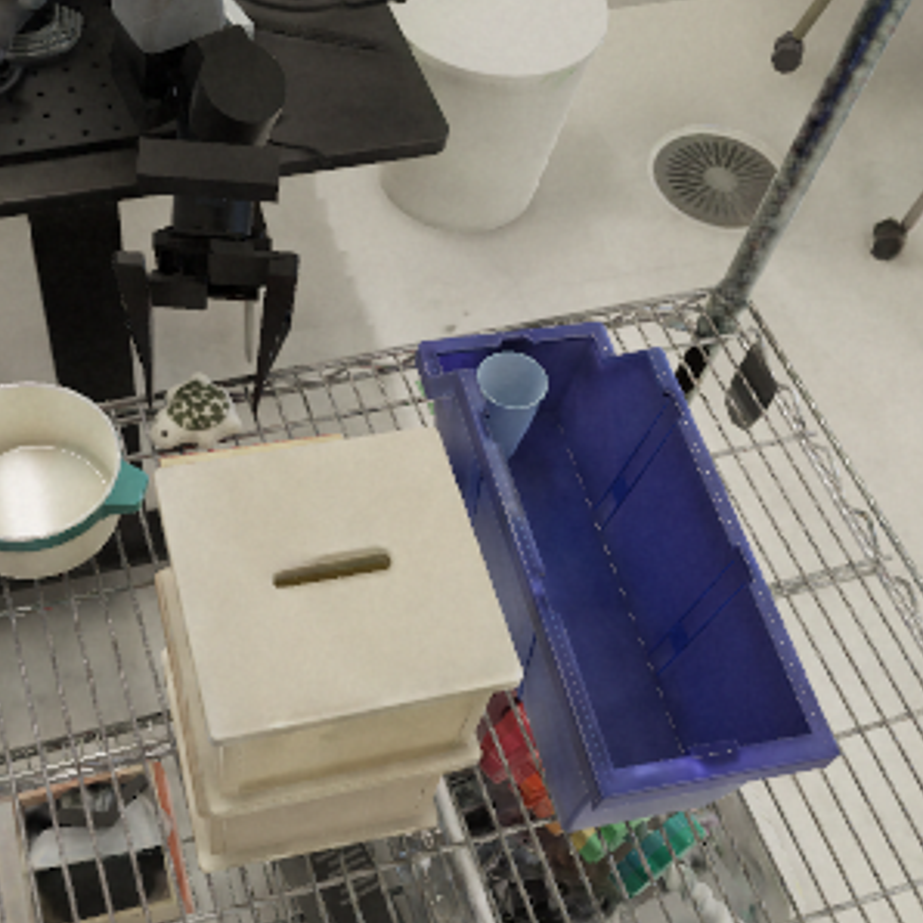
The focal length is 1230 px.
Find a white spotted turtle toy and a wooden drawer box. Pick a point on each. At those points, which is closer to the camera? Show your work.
White spotted turtle toy: at (196, 407), depth ≈ 87.5 cm
Wooden drawer box: at (289, 682), depth ≈ 56.0 cm
Comparison: 56.0 < 87.5
Closer to the camera: wooden drawer box
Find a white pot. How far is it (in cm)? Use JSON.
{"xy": [13, 478], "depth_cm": 86.0}
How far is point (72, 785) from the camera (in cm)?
112.1
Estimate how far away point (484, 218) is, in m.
1.977
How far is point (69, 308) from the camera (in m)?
1.166
